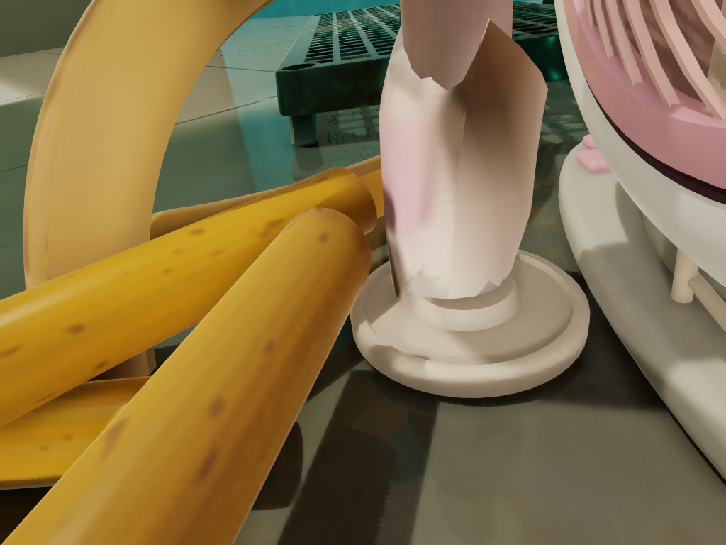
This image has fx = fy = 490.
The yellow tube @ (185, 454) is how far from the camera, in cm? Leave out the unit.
5.1
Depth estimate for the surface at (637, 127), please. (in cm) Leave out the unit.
8.7
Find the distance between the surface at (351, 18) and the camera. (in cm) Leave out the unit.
58.7
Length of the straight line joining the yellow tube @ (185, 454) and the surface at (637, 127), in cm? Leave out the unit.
8.9
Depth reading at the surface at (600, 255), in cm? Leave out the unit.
12.6
